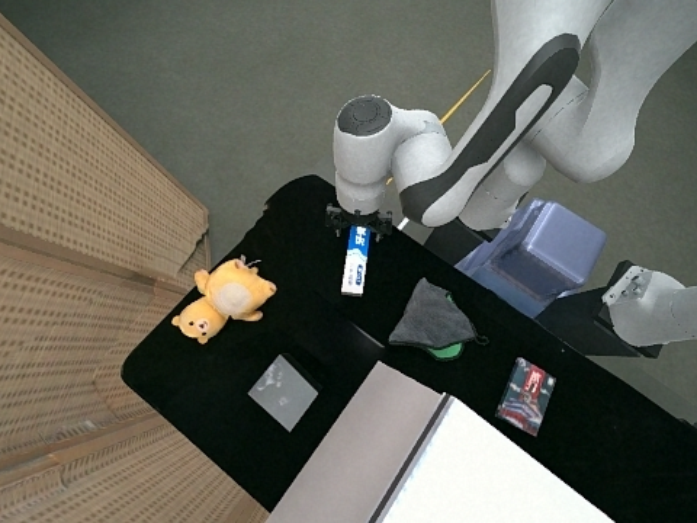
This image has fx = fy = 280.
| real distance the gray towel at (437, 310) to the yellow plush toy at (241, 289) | 0.468 metres |
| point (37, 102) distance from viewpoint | 0.774 metres |
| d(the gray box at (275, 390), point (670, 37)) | 0.803 metres |
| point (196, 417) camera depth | 0.668 metres |
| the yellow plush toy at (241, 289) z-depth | 0.646 metres |
